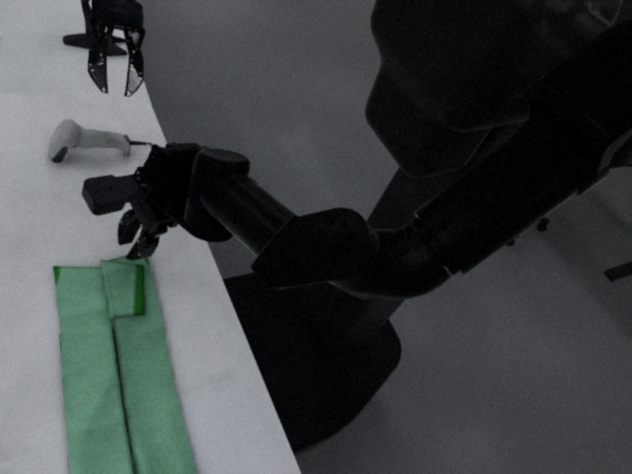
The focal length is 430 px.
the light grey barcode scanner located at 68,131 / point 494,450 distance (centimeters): 178.0
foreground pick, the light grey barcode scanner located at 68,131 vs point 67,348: point 67,348
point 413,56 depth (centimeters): 55.7
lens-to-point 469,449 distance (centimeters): 163.9
